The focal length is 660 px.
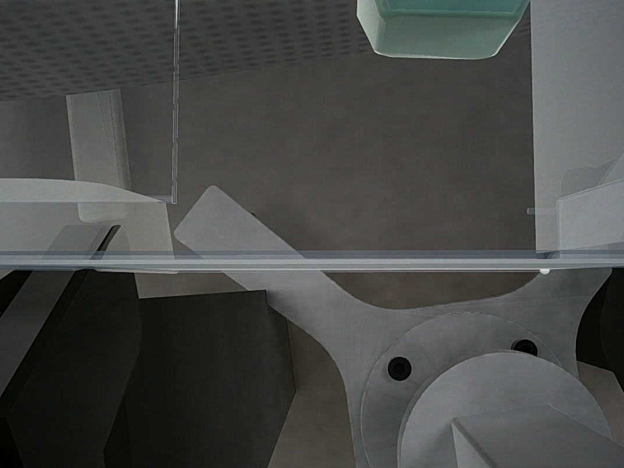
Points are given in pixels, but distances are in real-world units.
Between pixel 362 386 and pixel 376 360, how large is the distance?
0.098 feet

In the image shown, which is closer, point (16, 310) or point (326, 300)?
point (16, 310)

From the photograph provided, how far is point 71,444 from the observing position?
7.4 centimetres

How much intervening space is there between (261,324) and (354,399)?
5.64 inches

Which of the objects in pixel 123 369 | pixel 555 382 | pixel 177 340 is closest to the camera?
pixel 123 369

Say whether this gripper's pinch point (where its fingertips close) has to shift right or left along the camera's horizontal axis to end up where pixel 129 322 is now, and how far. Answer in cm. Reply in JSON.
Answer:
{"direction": "left", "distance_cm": 3.5}

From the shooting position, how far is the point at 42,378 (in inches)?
2.63

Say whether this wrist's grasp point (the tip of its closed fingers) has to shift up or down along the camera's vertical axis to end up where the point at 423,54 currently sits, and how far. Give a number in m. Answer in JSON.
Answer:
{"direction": "up", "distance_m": 0.034}

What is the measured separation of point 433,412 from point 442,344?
158 millimetres

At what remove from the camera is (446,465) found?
1.697 feet

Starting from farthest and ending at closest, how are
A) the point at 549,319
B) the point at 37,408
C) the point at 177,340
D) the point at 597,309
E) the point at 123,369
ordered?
the point at 597,309 → the point at 549,319 → the point at 177,340 → the point at 123,369 → the point at 37,408

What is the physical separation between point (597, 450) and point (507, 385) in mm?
141

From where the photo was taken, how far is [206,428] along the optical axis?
0.33 m

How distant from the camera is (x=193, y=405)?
1.019 feet

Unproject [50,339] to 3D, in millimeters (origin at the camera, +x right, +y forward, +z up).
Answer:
(-27, 69, -11)

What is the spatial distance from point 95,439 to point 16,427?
0.070 ft

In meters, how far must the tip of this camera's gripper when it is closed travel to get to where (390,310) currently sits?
0.60

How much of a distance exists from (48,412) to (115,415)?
0.84 inches

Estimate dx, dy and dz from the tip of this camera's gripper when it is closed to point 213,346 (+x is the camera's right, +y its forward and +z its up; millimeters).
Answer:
(-64, 282, -57)

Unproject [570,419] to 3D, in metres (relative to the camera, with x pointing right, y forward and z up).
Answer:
(0.181, 0.459, -0.130)

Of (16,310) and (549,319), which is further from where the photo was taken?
(549,319)

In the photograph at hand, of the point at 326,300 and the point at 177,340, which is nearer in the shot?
the point at 177,340

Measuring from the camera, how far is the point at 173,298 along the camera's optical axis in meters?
0.30

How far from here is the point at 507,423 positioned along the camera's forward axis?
47.3cm

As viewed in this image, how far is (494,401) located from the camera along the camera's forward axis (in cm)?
51.9

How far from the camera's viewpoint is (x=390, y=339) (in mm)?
684

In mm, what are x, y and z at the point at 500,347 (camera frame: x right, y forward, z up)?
(192, 670, -115)
